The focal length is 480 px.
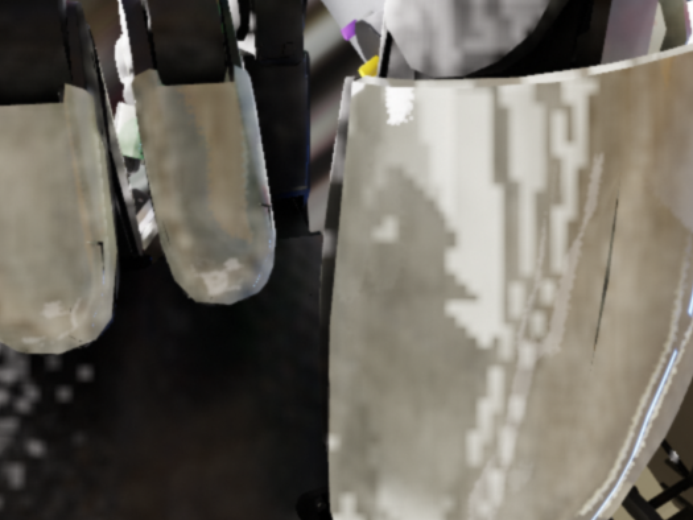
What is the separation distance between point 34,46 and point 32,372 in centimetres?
5.0

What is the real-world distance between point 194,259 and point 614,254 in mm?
47

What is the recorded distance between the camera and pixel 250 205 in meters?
0.064

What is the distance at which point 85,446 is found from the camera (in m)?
0.071

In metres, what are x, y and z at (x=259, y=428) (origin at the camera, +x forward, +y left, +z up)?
(0.078, 0.014, -0.027)

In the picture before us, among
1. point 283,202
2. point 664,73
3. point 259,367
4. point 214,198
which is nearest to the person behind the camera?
point 664,73

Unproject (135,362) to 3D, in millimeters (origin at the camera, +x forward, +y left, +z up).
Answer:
(81, 37, -18)

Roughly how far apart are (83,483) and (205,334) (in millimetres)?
30

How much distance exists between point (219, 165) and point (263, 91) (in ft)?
0.143

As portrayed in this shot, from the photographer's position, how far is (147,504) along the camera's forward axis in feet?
0.222

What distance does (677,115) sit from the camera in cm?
2.9

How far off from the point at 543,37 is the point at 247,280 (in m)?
0.044

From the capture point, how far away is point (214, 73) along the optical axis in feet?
0.235

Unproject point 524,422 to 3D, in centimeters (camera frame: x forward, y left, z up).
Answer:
(3.4, -1.2, -1.1)

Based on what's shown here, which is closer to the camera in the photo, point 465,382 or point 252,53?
point 465,382

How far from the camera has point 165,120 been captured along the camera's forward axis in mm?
62

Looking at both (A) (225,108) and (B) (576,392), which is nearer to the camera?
(B) (576,392)

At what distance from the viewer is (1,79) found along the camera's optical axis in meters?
0.059

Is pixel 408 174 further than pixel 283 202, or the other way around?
pixel 283 202

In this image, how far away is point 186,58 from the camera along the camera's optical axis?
0.069 m

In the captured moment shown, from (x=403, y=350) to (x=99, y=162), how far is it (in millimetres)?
45

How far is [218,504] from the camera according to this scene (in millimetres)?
70

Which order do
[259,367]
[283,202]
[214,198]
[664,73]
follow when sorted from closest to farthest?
[664,73], [214,198], [259,367], [283,202]
